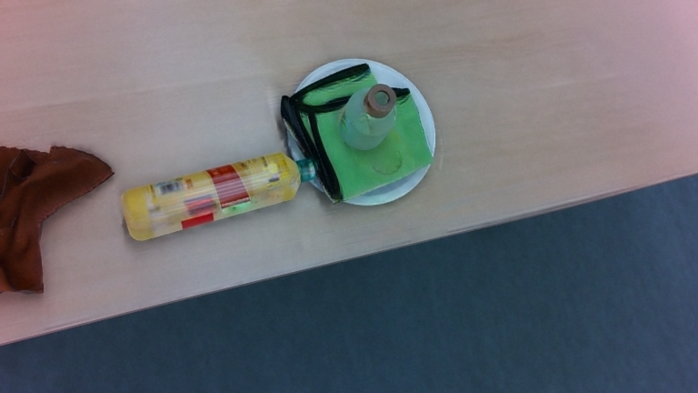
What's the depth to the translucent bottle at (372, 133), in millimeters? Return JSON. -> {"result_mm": 786}
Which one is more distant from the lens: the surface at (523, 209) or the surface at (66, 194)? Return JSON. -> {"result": "surface at (523, 209)"}
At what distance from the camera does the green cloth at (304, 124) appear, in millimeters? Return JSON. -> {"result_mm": 829}
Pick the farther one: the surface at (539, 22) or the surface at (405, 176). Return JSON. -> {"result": "surface at (539, 22)"}
